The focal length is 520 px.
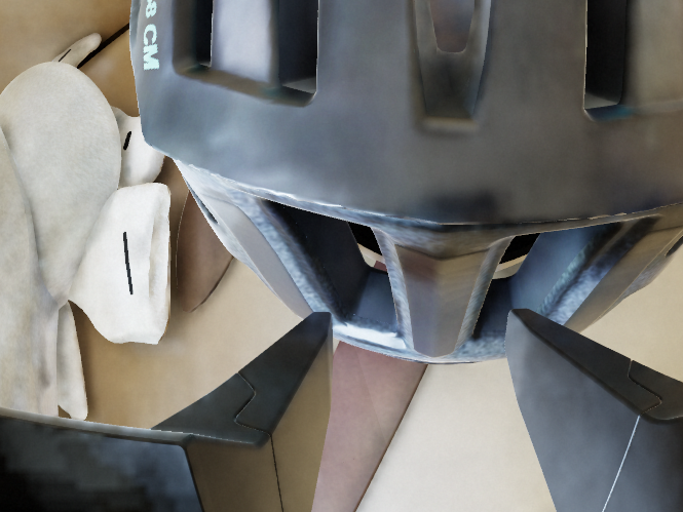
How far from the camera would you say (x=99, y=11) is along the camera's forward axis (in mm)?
370

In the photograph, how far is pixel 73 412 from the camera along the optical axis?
27.6cm

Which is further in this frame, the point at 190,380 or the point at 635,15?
the point at 190,380

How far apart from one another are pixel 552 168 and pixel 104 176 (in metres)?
0.259

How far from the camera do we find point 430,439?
21.7 centimetres

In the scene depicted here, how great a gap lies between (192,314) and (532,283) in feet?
0.590

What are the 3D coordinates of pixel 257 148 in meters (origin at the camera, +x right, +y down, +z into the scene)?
(-0.016, -0.020, 0.095)

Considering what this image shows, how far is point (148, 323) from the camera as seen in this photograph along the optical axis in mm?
247

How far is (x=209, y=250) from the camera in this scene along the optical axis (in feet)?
0.859

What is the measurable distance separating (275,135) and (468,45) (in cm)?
4.5

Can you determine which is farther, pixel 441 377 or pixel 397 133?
pixel 441 377

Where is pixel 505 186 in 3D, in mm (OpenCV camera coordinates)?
(27, -12, 83)

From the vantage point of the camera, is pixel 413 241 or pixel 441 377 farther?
pixel 441 377

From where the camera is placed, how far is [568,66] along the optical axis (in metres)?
0.083

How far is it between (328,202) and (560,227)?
4.4cm

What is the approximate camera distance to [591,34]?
101 mm

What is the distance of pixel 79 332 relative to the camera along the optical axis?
11.63 inches
